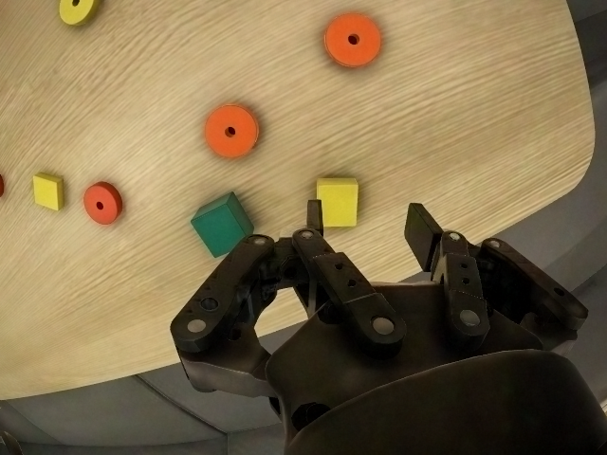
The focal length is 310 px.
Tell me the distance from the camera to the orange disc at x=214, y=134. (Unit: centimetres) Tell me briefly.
Roughly 19.6 cm.
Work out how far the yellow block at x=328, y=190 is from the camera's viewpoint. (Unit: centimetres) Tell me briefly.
21.0 cm, roughly.
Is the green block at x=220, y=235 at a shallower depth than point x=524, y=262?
No
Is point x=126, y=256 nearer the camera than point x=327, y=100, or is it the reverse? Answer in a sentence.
Point x=327, y=100 is nearer the lens.
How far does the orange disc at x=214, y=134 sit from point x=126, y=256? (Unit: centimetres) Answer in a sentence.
It's about 14.8 cm.
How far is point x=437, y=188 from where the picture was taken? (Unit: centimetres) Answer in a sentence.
Its depth is about 22.6 cm.
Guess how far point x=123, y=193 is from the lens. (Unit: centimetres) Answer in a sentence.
It's about 22.5 cm away.
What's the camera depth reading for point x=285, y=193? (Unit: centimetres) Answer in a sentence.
The depth is 22.8 cm.
